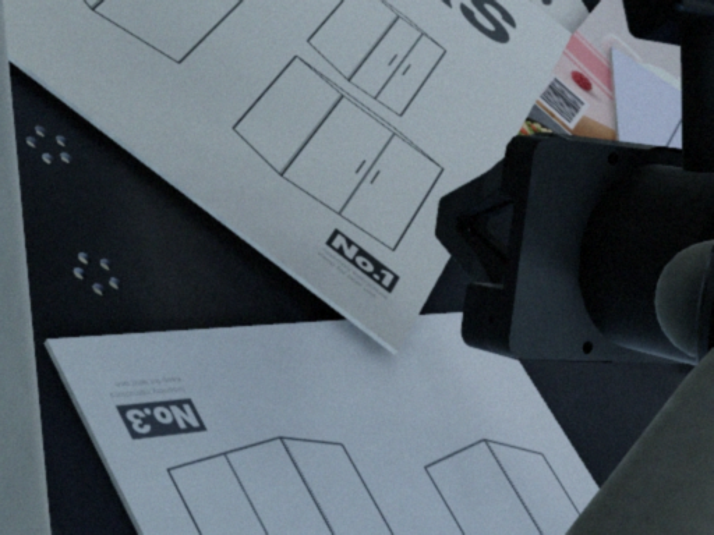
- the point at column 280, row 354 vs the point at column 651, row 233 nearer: the point at column 651, row 233
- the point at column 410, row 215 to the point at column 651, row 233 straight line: 17.9 cm
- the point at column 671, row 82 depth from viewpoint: 90.7 cm
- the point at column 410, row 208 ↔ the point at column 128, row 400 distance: 18.2 cm
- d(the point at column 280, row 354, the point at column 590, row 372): 15.6 cm
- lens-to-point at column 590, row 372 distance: 70.2 cm
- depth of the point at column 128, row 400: 54.1 cm
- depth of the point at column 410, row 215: 68.5 cm
